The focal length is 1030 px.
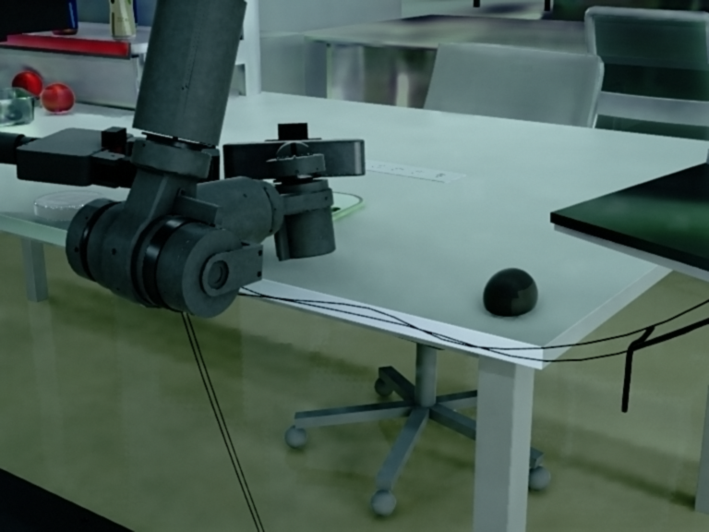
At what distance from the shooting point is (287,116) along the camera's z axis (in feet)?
7.685

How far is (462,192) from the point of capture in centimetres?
166.8

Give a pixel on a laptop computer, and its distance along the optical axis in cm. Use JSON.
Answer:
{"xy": [652, 220], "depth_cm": 91.2}

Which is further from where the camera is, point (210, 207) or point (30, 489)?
point (30, 489)

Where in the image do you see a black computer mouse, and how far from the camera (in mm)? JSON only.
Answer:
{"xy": [504, 286], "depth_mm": 1140}

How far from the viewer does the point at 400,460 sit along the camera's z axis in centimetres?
217.2

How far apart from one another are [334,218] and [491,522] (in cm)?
50.3

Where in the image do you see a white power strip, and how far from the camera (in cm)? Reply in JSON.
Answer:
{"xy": [370, 166], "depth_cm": 184.6}

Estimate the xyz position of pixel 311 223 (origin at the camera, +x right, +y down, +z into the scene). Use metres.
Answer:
(-0.045, -0.044, 1.084)

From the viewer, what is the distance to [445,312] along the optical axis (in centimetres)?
115.0

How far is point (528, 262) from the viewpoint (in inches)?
51.91

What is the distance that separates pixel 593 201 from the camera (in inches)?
38.46

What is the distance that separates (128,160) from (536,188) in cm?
66.6

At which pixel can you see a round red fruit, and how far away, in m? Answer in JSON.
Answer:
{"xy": [58, 92], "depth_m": 2.365}

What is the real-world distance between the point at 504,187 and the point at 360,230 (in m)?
0.343

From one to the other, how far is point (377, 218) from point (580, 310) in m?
0.447

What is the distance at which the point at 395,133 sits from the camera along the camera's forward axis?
214.8cm

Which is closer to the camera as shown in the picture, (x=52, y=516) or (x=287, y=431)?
(x=52, y=516)

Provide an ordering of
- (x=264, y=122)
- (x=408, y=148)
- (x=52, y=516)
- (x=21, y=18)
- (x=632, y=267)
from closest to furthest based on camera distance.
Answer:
(x=21, y=18), (x=632, y=267), (x=52, y=516), (x=408, y=148), (x=264, y=122)

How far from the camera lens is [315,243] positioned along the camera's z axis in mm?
1087

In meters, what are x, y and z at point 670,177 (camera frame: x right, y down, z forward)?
(0.316, -0.088, 1.025)
